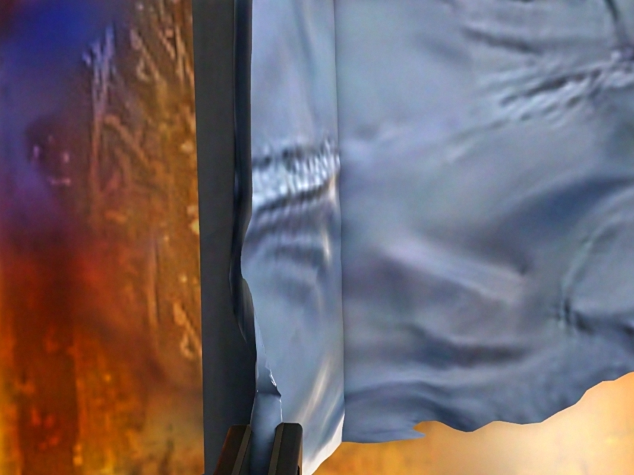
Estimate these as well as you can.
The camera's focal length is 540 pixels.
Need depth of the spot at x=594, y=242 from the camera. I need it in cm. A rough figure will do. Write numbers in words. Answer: Forty centimetres
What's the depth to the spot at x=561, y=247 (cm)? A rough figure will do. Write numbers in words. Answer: Forty centimetres
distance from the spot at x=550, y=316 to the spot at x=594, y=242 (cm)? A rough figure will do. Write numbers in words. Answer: Six centimetres
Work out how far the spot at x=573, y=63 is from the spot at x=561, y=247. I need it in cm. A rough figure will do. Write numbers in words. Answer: Fourteen centimetres
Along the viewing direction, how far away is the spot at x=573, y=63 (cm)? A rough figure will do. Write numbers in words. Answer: Forty-one centimetres
